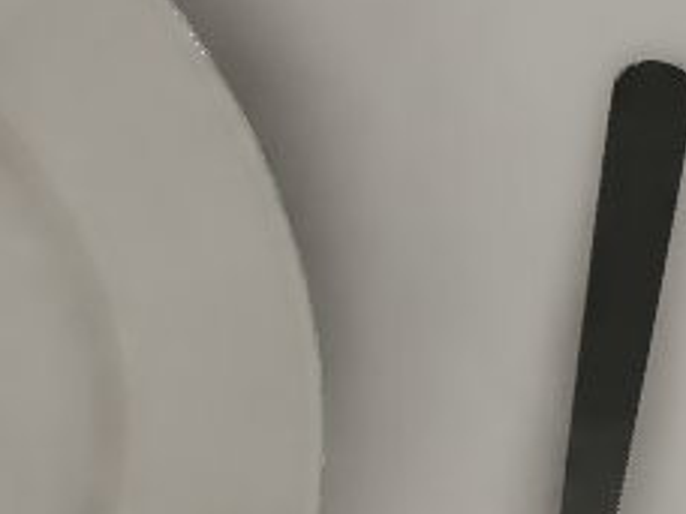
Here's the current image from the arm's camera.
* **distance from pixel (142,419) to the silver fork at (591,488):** 89 millimetres.
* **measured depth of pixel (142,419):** 287 millimetres.
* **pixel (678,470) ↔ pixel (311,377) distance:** 85 millimetres.
